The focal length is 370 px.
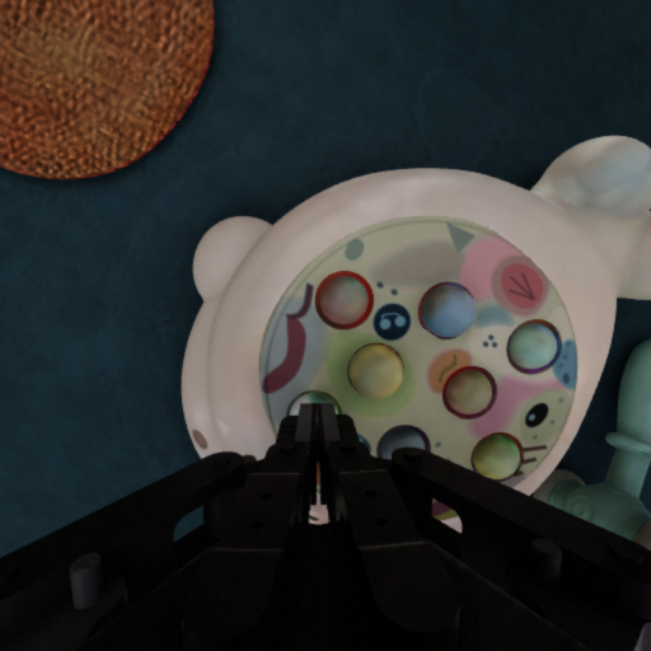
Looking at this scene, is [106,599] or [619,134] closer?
[106,599]

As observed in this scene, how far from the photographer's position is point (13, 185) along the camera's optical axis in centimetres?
19.4

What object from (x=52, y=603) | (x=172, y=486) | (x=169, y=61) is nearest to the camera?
(x=52, y=603)

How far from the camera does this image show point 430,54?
19.3 cm

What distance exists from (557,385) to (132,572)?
177mm

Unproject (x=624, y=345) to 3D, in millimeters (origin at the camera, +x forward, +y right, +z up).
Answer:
(223, 180, -12)

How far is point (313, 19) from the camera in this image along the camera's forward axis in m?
0.19

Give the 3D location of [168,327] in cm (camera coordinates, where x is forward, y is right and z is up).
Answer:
(20.9, -8.8, -0.1)

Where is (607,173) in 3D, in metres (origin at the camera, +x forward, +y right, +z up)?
(0.154, 0.116, 0.063)

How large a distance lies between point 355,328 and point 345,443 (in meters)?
0.06

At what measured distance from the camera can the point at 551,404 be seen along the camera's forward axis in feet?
0.57

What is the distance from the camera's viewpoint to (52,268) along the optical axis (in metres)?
0.20

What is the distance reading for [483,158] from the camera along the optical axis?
20.2 centimetres

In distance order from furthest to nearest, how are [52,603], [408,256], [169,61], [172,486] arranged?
1. [169,61]
2. [408,256]
3. [172,486]
4. [52,603]

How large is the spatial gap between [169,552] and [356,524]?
4.6 cm

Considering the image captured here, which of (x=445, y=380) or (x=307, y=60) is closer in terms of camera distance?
(x=445, y=380)

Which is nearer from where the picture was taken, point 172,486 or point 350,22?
point 172,486

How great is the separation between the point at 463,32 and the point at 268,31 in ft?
0.33

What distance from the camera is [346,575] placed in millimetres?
66

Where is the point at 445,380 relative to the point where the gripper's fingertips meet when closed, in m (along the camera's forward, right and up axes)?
(0.021, 0.058, 0.018)

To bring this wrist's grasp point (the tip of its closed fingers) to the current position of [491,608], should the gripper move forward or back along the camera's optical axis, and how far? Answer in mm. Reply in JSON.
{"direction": "back", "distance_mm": 89}

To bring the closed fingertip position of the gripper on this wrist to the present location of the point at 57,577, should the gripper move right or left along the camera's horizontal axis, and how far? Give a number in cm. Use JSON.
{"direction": "left", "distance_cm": 4.5}

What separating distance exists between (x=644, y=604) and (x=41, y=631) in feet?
0.34

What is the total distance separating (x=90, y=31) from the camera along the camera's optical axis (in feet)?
0.59

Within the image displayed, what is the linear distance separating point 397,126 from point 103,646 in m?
0.22

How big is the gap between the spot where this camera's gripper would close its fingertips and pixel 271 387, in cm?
3.1

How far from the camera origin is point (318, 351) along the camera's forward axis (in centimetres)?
16.4
